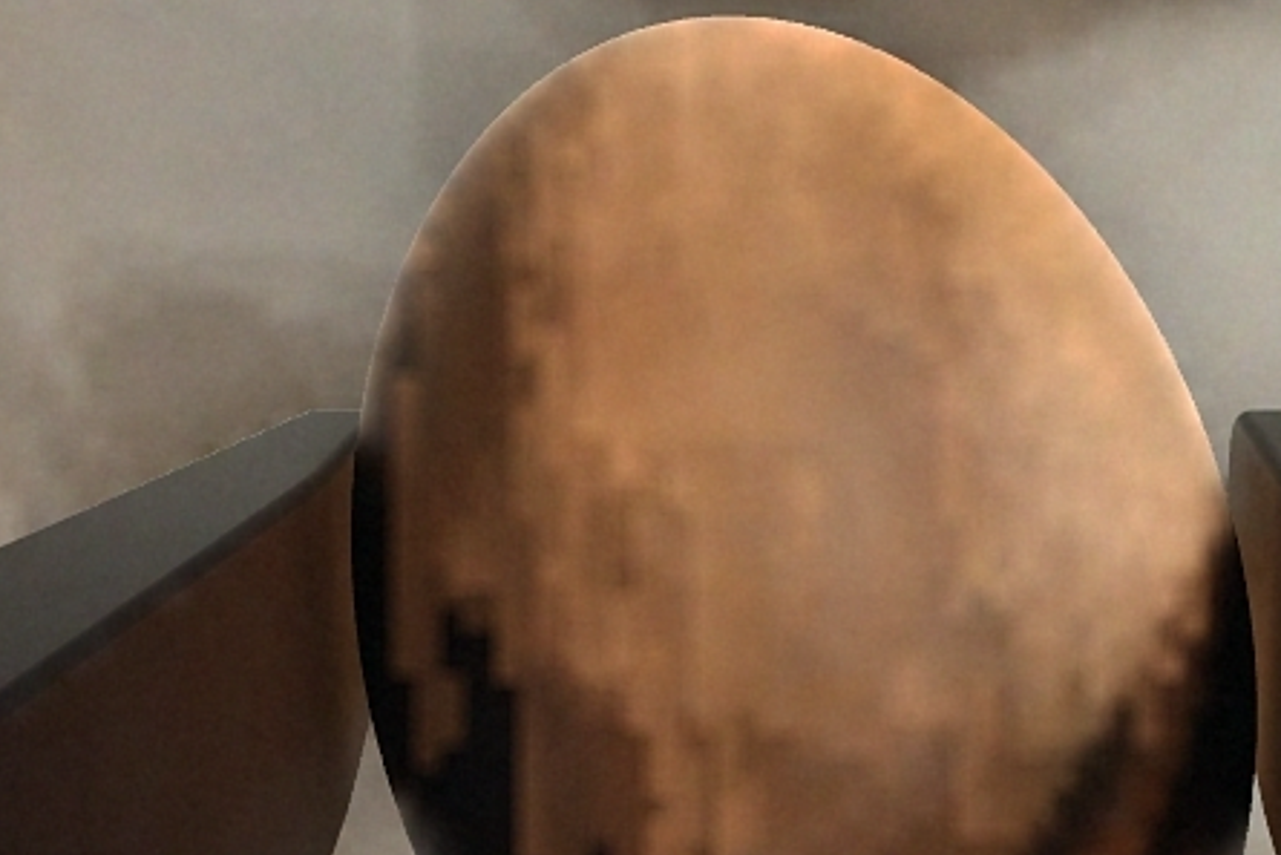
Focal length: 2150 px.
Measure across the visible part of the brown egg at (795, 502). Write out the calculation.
True size ≈ 4.0 cm
Endpoints: (351, 502), (1228, 502)
Apparent size = 1228 − 351 = 877 px
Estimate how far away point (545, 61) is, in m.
0.160
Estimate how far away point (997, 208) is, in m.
0.098
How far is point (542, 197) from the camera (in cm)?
9.6
